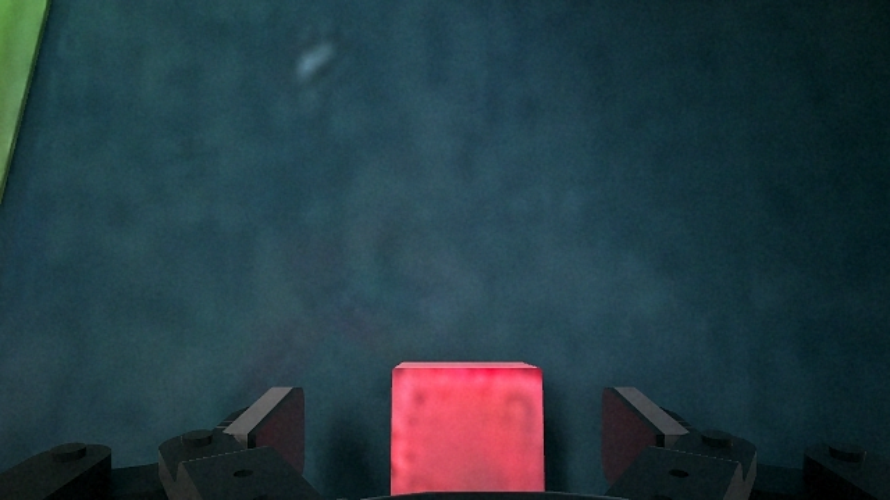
the point at (10, 125) left-right relation to gripper: Left.
the point at (10, 125) approach depth from the jaw tips: 0.034 m.
offset from gripper axis to the point at (683, 271): Right by 0.067 m, then up by 0.036 m.
up/down move to align with the point at (10, 125) (tool frame): Up by 0.079 m.
the point at (9, 360) horizontal side vs hand: Left.
vertical aim offset for the point at (9, 360), gripper frame: Up by 0.011 m.
TCP to the point at (683, 271) along tool axis: 0.029 m.
jaw tips to the point at (9, 360) forward along the approach axis: 0.024 m.
